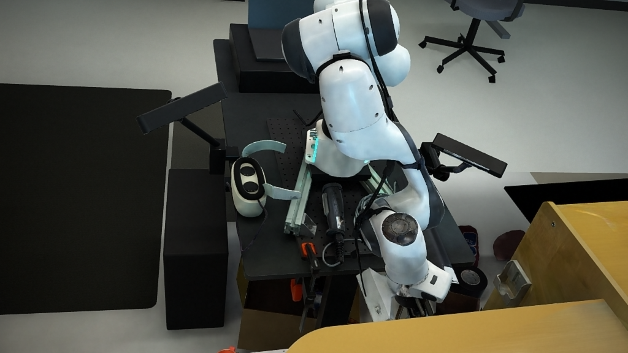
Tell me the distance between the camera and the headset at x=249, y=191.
about 138 cm
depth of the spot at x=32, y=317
about 187 cm
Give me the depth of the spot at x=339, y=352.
about 81 cm
